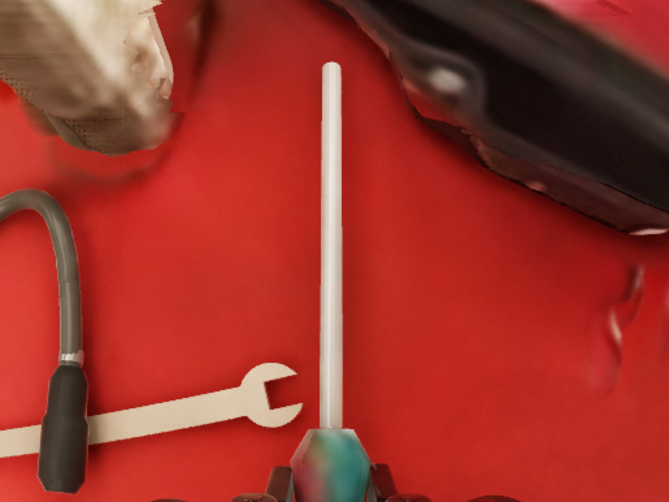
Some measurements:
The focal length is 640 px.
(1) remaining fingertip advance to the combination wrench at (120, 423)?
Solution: The combination wrench at (120, 423) is 3.9 centimeters ahead.
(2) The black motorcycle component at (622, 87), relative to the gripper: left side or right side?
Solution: Right for the black motorcycle component at (622, 87).
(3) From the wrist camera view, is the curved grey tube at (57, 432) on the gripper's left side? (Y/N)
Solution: Y
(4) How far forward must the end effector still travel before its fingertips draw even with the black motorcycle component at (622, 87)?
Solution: It's 1.3 centimeters.
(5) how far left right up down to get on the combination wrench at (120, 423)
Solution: Move the gripper 8.1 centimeters left and 1.2 centimeters up.
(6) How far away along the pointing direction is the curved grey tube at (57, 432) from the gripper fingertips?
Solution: 2.0 centimeters from the fingertips.
